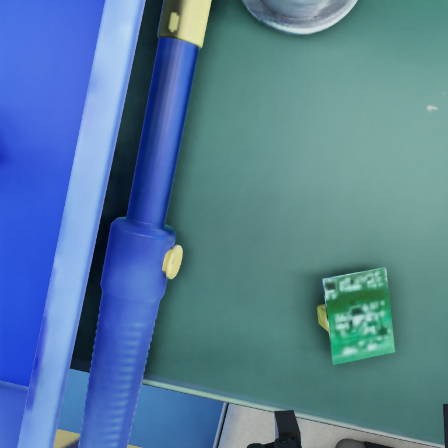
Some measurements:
The blue desoldering pump at <116, 358> appears at a camera distance of 25.3 cm.
The TCP must translate sideways to align with the point at <434, 289>, by 6.1 cm to the right.
From the fingertips, the distance to the circuit board at <359, 307> comes to 8.0 cm.
Comparing distances from the fingertips to the point at <48, 411> and to the point at <263, 345>, the shorter one belongs to the point at <263, 345>.
The forward offset of the point at <434, 289> from the gripper's fingertips along the tool axis is 8.8 cm.
Centering the tool tip on the blue desoldering pump at <116, 358> calls for a sideways translation of 11.4 cm to the left.
